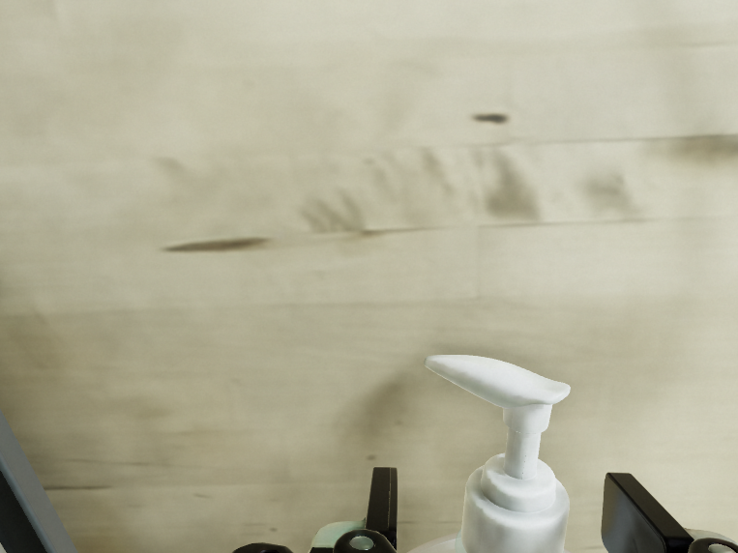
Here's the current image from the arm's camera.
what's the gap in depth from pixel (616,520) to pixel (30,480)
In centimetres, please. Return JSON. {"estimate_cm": 2.7}
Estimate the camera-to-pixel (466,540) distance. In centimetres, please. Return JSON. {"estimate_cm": 15.7}
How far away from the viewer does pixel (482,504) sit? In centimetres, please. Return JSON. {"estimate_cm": 15.1}
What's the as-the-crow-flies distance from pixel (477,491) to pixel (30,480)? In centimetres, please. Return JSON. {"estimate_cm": 13.4}
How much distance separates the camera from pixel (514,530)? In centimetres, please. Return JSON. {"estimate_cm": 14.4}
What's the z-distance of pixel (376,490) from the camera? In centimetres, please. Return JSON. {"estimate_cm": 13.7}
